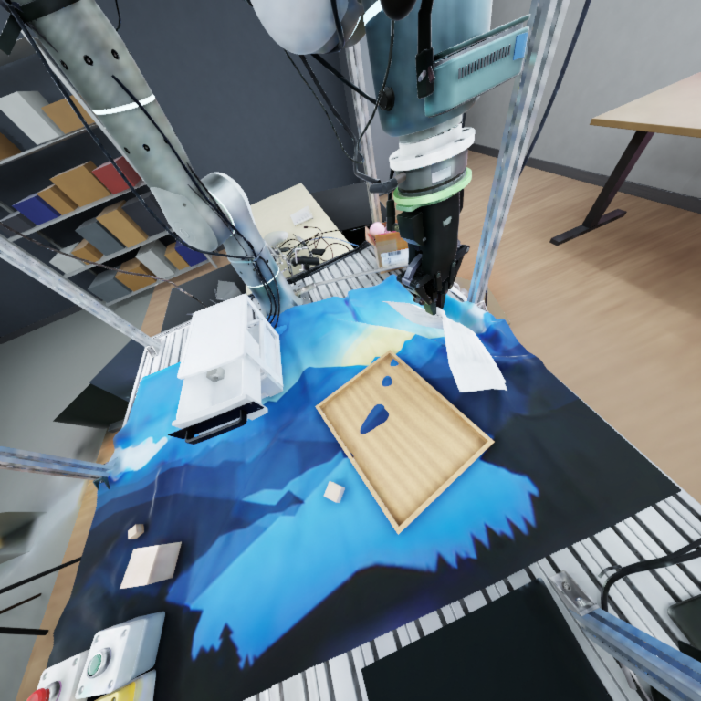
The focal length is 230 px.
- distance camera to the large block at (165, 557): 47 cm
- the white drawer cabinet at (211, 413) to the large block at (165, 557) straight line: 32 cm
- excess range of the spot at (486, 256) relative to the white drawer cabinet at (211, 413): 7 cm
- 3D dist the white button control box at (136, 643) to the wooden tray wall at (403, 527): 50 cm
